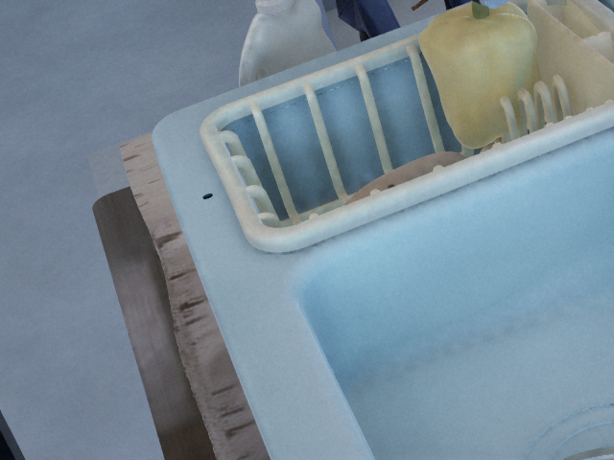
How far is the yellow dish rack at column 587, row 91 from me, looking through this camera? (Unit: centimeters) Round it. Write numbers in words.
Sixty centimetres.
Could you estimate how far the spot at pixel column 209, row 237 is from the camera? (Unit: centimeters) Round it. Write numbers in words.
Fifty-seven centimetres.
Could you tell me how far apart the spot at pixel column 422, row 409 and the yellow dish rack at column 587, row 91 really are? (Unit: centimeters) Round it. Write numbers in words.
Sixteen centimetres.
